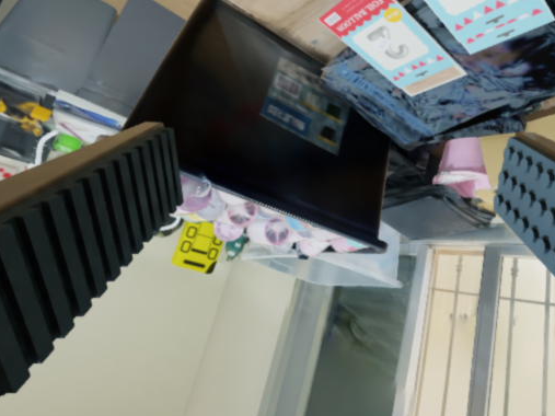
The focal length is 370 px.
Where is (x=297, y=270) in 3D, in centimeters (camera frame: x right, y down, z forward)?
(10.0, 28.7, 171.4)

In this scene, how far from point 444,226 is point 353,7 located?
81.2 centimetres

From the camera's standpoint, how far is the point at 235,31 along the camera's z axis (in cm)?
70.6

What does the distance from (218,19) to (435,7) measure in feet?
1.318

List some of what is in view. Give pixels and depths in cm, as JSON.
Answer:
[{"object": "large black tub", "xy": [280, 126], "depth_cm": 72.2}, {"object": "foil balloon package", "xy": [429, 84], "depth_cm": 64.6}, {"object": "crumpled plastic bag", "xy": [501, 69], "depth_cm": 56.6}, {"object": "number zero package", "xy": [498, 33], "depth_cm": 49.2}]

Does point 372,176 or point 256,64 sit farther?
point 372,176

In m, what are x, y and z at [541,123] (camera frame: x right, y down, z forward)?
(0.537, -0.172, 0.669)

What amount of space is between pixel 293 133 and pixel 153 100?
0.259m

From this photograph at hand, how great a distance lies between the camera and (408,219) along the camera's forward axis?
3.836ft

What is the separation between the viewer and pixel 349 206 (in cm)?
77.7

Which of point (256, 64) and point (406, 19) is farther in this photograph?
point (256, 64)

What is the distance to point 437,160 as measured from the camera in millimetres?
1054

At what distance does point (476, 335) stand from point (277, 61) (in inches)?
36.35

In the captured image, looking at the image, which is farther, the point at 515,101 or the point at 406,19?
the point at 515,101

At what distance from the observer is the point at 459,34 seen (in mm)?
515

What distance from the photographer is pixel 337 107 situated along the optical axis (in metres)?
0.791

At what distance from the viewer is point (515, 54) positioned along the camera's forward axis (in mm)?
524

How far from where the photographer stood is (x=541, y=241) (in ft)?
0.208
